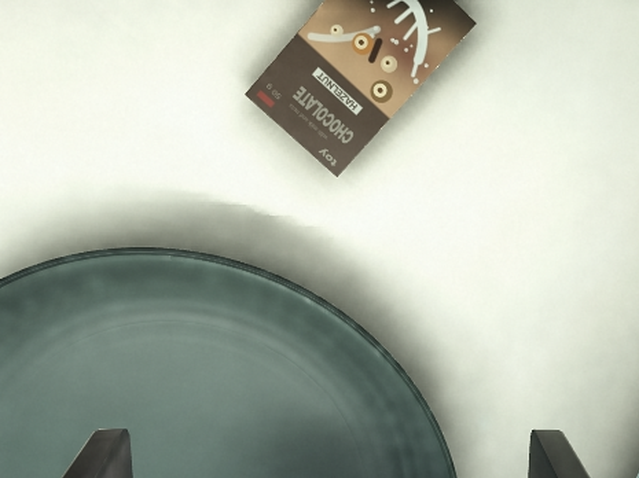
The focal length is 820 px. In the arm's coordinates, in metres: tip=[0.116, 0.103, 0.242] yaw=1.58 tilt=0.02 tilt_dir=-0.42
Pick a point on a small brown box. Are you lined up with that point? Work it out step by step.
Small brown box: at (359, 76)
Where the gripper would land: (344, 260)
Offset right in the picture ≈ 0.006 m
Offset up in the picture ≈ 0.077 m
Picture right, in the arm's axes = (cos(yaw), sin(yaw)) = (cos(1.58), sin(1.58)) = (-0.009, 1.000)
Picture up, in the arm's axes = (-sin(yaw), cos(yaw)) = (-1.000, -0.009)
Move = offset right × picture right + offset up × picture up = 0.006 × (-0.009, 1.000) + 0.077 × (-1.000, -0.009) = (-0.077, 0.005) m
New position = tip + move = (0.116, 0.103) + (-0.077, 0.005) = (0.039, 0.108) m
Length of the move = √((-0.077)² + 0.005²) = 0.077 m
Lined up (within 0.02 m)? 0.077 ≥ 0.02, so no
